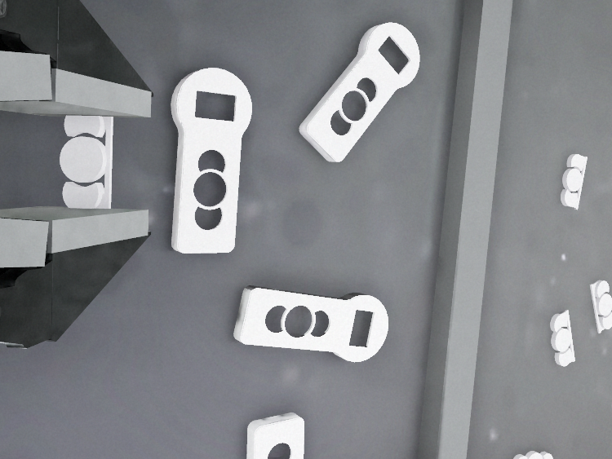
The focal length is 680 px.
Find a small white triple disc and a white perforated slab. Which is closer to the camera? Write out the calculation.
Small white triple disc: at (77, 155), depth ≈ 15.9 cm
White perforated slab: at (260, 441), depth ≈ 22.5 cm
Depths: 15.9 < 22.5
Closer to the camera: small white triple disc
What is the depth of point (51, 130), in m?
0.191
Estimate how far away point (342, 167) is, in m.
0.248
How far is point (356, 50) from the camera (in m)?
0.250
